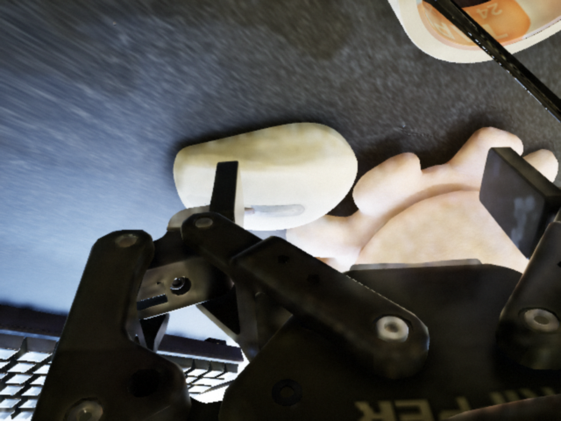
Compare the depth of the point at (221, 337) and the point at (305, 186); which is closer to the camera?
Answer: The point at (305, 186).
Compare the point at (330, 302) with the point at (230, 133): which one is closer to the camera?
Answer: The point at (330, 302) is closer.
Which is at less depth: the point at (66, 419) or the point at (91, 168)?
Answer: The point at (66, 419) is closer.
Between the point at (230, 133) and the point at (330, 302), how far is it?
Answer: Approximately 15.3 centimeters.
